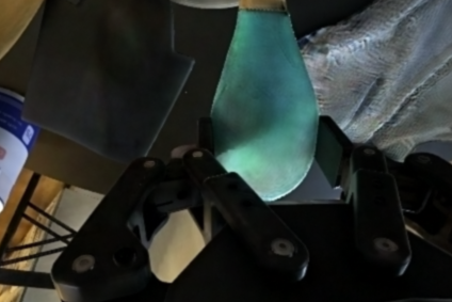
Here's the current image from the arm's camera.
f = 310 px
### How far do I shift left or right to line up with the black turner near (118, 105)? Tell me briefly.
My estimate is 3.3 in to the left.

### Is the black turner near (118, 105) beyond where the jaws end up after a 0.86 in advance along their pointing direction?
Yes

